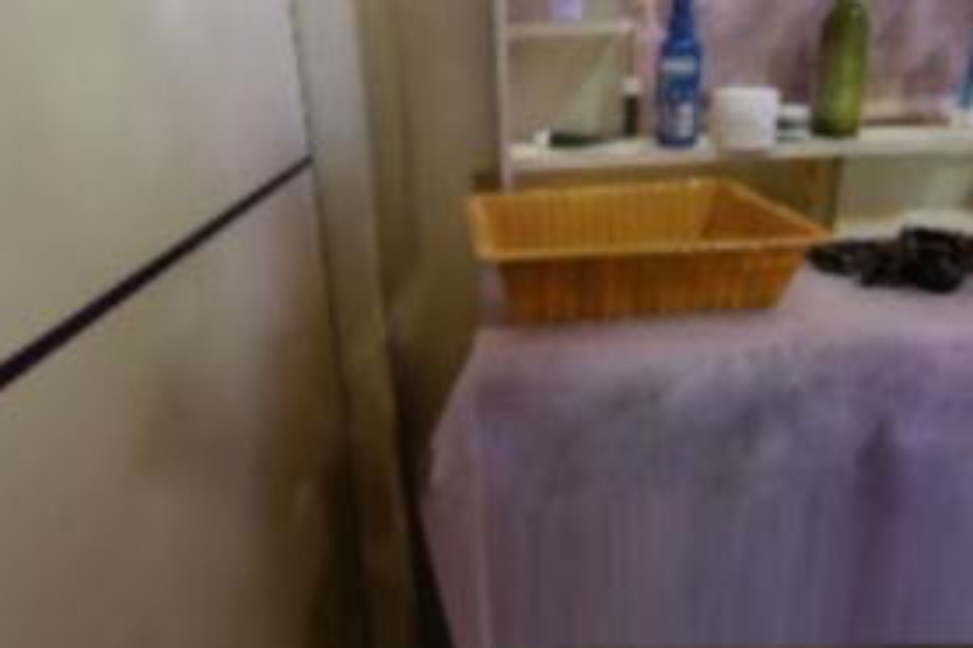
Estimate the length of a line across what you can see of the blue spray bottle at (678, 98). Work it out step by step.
True size ~ 12.5 cm
Edge pixels: (676, 146), (682, 14)
Size in the image = sqrt((682 - 676)**2 + (146 - 14)**2) = 132 px
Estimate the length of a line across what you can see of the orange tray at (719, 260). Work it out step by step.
True size ~ 25.1 cm
Edge pixels: (493, 259), (836, 237)
Size in the image = sqrt((836 - 493)**2 + (259 - 237)**2) = 344 px
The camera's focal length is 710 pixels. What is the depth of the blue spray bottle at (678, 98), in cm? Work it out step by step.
Depth = focal length * true size / size in the image = 710 * 12.5 / 132 = 67.2 cm
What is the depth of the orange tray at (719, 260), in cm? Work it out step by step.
Depth = focal length * true size / size in the image = 710 * 25.1 / 344 = 51.8 cm
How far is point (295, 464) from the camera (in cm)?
67.7
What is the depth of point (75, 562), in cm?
34.0
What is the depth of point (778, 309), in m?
0.564
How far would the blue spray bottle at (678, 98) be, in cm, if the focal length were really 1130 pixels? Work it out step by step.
Depth = focal length * true size / size in the image = 1130 * 12.5 / 132 = 107.0 cm
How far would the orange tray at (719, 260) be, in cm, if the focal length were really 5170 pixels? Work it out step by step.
Depth = focal length * true size / size in the image = 5170 * 25.1 / 344 = 377.2 cm
